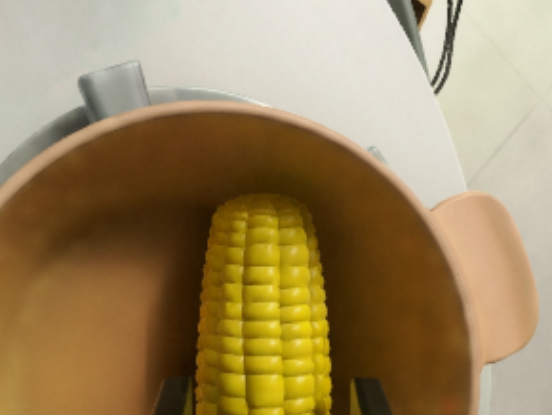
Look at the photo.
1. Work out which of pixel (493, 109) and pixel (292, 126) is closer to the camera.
Pixel (292, 126).
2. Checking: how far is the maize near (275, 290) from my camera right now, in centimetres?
20.1 cm.
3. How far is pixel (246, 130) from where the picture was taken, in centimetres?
19.4 cm.
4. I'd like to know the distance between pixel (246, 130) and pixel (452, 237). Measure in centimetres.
5.1 cm.
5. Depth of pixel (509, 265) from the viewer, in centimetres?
20.2 cm.
